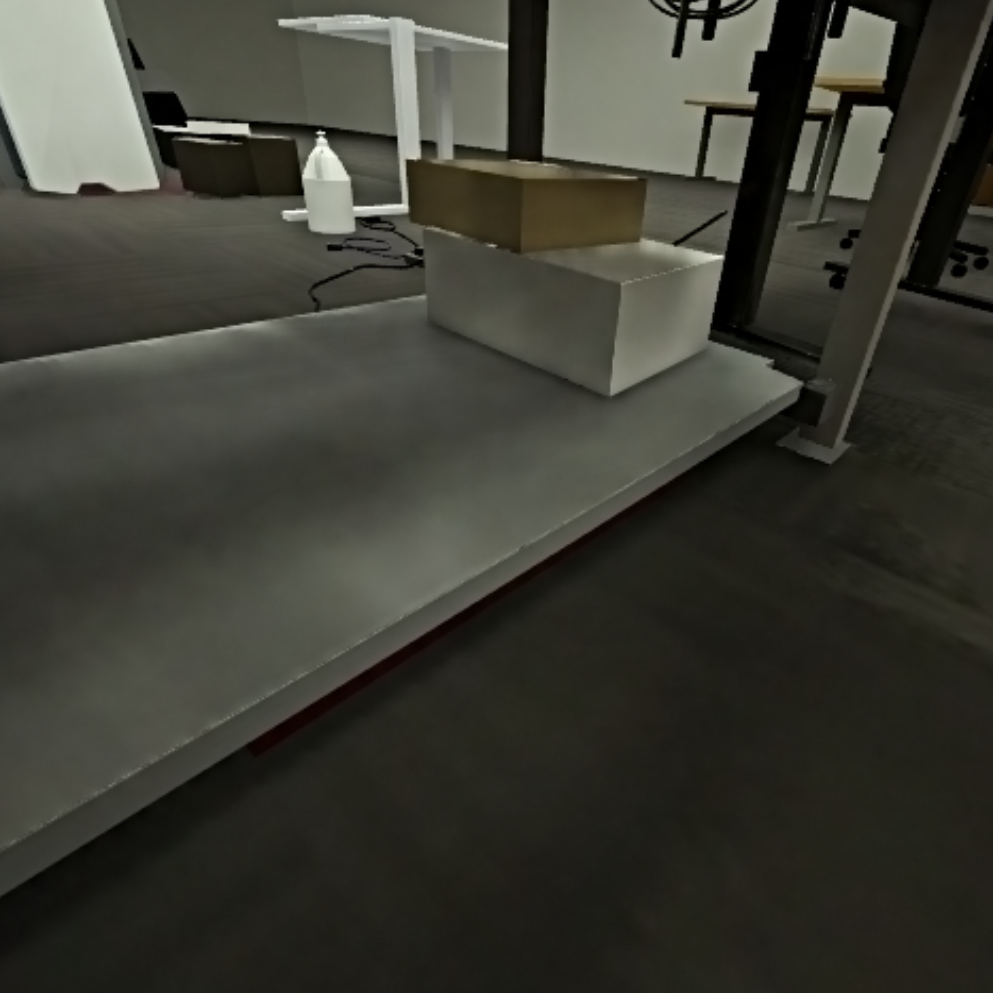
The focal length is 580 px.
I'm wondering whether the white box @ (651, 322) is less wide than 8 centimetres.
nope
Based on this photo, what's the distance between the white box @ (651, 322) and the brown box @ (460, 190)? Measure in centimetres. Round it.
34 centimetres
longest dimension the white box @ (651, 322)
Measure in centimetres. Round it.
46 centimetres
How far back from the lens is the white box @ (651, 322)? Measure in centimetres. Round it.
77 centimetres
Would you say the white jug or the brown box @ (460, 190) is farther from the camera?
the white jug
